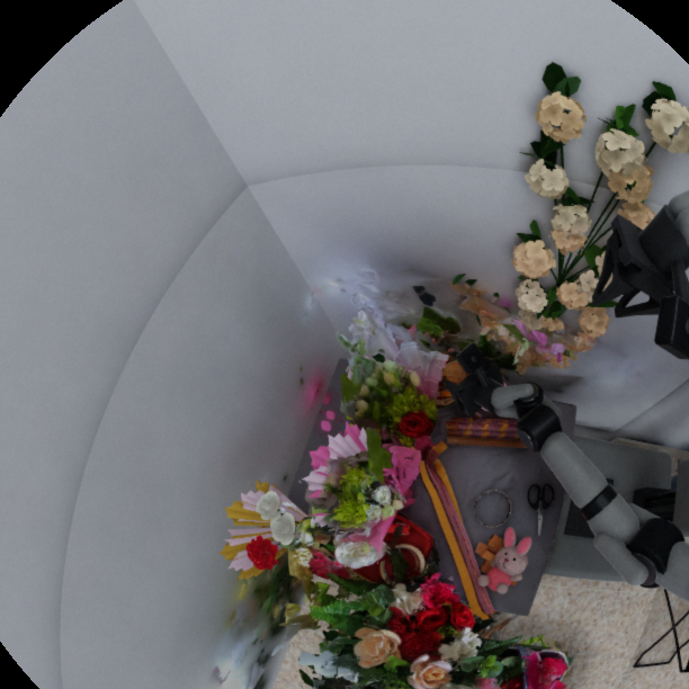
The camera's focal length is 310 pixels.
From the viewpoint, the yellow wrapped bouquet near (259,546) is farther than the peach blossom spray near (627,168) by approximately 9.8 inches.
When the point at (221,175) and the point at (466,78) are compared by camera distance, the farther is the point at (221,175).
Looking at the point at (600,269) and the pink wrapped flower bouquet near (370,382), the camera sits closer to the point at (600,269).
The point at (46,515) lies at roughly 8.9 inches from the camera.
